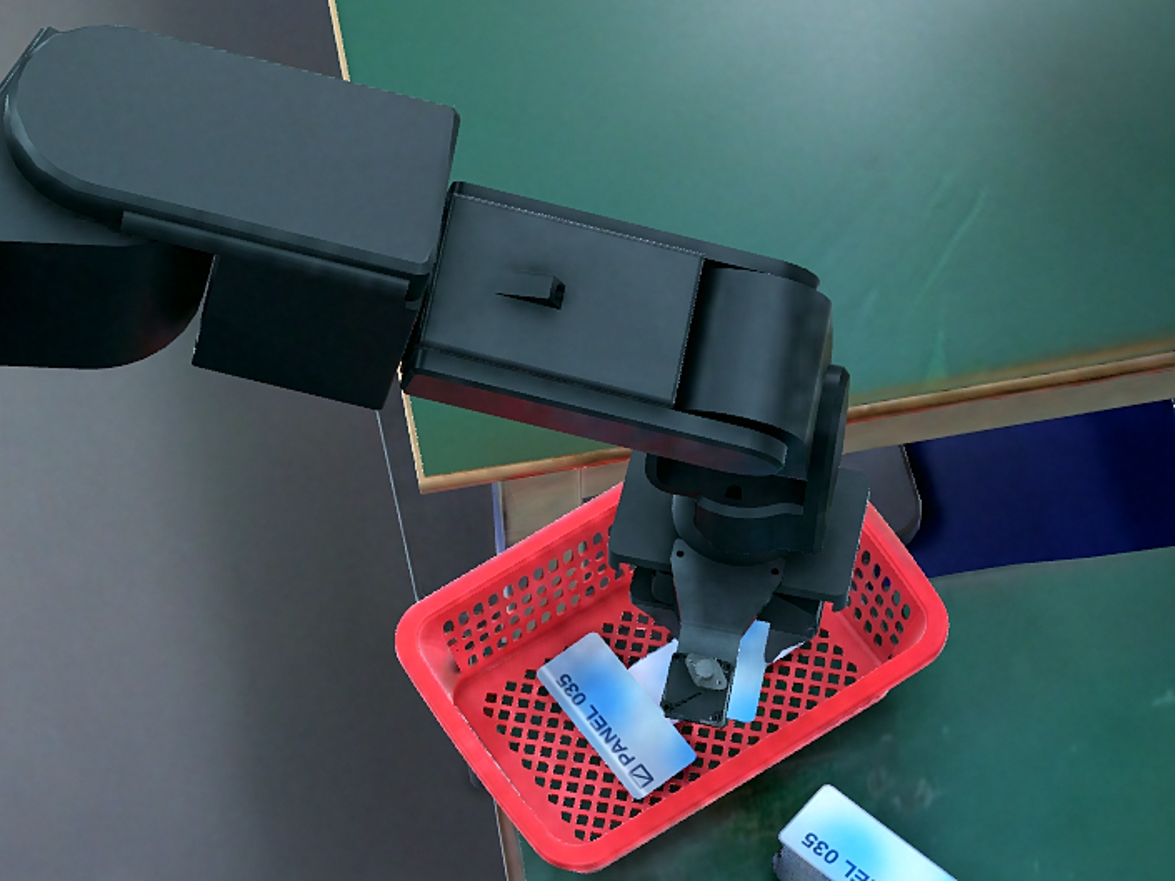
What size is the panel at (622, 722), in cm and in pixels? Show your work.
Physical size ~ 8.2 cm
Edge pixels: (565, 651), (668, 780)
Size in the image = sqrt((668 - 565)**2 + (780 - 651)**2) = 165 px
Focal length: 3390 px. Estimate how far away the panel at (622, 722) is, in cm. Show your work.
Distance from the camera = focal length * physical size / size in the image = 3390 * 8.2 / 165 = 168.5 cm
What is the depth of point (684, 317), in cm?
128.6
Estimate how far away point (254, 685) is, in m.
2.456
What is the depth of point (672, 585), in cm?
143.0
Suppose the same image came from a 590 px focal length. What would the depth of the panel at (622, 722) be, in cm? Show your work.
Distance from the camera = focal length * physical size / size in the image = 590 * 8.2 / 165 = 29.3 cm
